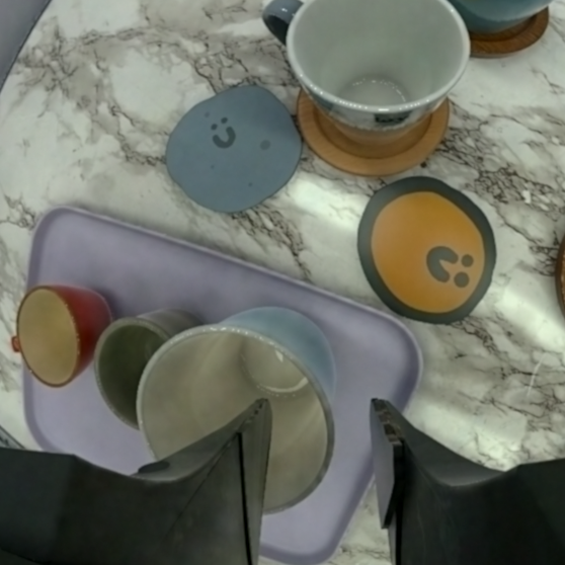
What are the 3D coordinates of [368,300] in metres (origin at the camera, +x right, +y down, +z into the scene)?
(0.052, 0.010, 0.224)

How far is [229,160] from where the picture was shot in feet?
0.76

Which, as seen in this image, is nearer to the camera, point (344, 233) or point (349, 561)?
point (344, 233)

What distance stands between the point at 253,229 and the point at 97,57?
21.1 cm

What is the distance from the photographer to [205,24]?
0.23 m

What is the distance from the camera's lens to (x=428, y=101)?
12.0 cm

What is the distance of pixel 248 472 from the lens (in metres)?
0.10

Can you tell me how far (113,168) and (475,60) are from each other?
0.25m

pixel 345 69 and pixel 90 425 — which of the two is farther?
pixel 90 425

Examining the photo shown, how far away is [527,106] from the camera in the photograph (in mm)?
190

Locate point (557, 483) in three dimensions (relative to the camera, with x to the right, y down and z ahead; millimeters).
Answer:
(27, 19, 26)

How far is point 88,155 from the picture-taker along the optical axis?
258mm

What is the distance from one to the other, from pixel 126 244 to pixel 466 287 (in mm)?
228

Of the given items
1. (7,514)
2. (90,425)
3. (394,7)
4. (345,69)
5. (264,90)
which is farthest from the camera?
(90,425)

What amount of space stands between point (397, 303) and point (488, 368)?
75mm

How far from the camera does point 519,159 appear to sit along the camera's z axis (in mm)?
195

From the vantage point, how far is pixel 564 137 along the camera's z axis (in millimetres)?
186
